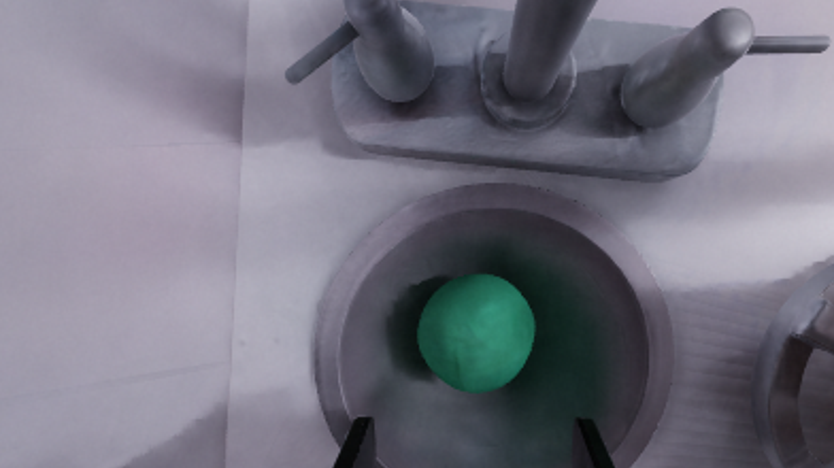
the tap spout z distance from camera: 9.8 cm
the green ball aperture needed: 6.0 cm
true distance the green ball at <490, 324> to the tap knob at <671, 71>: 11.9 cm
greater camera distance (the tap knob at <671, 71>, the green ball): The green ball
